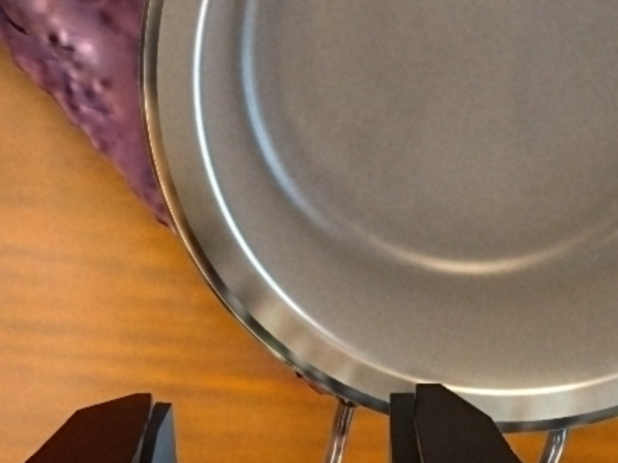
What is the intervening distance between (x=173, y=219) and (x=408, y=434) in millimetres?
43

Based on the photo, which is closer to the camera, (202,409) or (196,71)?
(196,71)

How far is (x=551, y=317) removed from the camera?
5.72 inches

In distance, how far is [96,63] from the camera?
0.148 meters

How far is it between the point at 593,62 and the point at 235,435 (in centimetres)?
10.3

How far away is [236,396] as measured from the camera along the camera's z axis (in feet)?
0.594

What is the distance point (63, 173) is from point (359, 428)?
7.9 cm

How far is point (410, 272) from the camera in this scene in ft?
0.515

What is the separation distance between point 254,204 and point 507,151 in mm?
47

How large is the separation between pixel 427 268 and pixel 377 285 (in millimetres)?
12

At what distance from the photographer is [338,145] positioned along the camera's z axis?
5.96 inches

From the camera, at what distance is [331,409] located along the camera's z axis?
18.1cm

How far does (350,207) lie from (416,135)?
0.017 meters

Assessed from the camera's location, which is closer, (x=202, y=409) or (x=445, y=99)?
(x=445, y=99)

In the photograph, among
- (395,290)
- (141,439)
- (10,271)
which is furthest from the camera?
(10,271)

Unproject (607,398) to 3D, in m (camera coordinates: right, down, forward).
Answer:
(0.044, 0.024, 0.128)

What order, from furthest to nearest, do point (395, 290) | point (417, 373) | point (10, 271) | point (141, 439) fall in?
point (10, 271)
point (395, 290)
point (417, 373)
point (141, 439)

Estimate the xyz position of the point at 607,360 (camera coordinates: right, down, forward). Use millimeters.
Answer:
(44, 19, 129)

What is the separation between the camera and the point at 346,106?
149mm

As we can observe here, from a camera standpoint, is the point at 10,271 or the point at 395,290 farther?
the point at 10,271

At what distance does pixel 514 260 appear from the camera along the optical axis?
6.20 inches

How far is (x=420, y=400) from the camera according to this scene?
0.354 feet

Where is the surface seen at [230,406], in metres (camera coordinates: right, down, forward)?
(-0.016, 0.036, 0.182)
